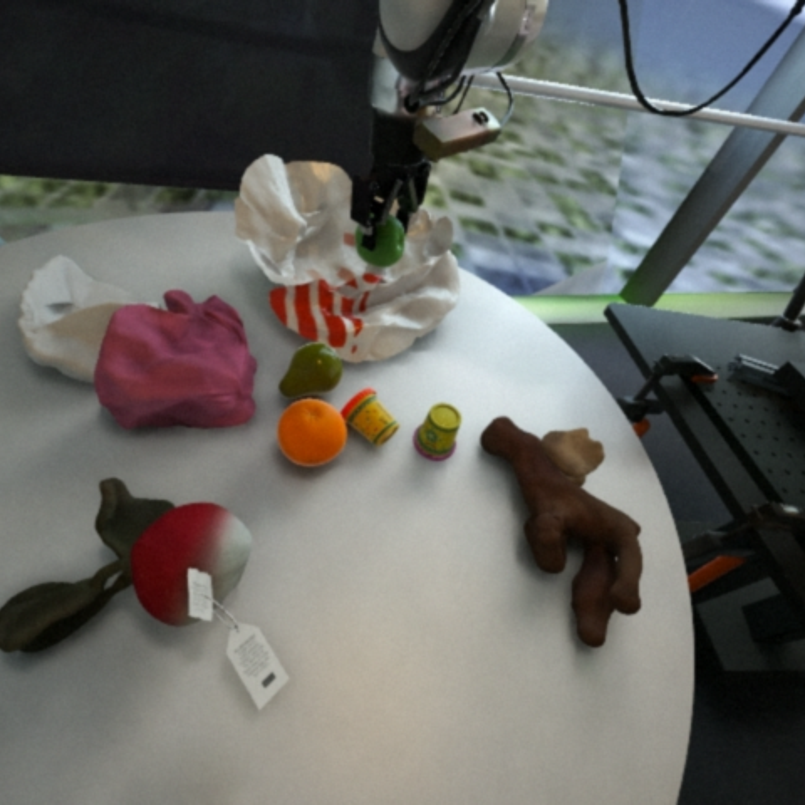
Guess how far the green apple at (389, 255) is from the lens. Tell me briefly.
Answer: Approximately 619 millimeters.
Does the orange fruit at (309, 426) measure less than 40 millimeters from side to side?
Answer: No
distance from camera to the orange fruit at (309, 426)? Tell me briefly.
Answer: The camera is 406 millimeters from the orange fruit at (309, 426).
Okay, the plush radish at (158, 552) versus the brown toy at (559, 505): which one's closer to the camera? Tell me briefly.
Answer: That would be the plush radish.
